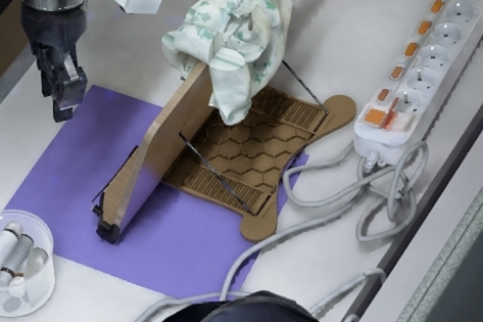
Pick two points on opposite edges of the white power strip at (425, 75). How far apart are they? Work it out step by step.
Real size ≈ 8.0 cm
Edge pixels: (396, 57), (450, 90)
Size in pixels = √((450 − 396)² + (90 − 57)²) = 63 px
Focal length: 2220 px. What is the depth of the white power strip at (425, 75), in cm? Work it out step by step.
Depth = focal length × real size / size in pixels = 2220 × 8.0 / 63 = 281.9 cm
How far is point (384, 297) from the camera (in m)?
2.63
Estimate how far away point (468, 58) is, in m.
2.82
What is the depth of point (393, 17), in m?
2.90
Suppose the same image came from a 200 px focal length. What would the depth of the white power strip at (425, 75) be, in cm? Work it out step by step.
Depth = focal length × real size / size in pixels = 200 × 8.0 / 63 = 25.4 cm
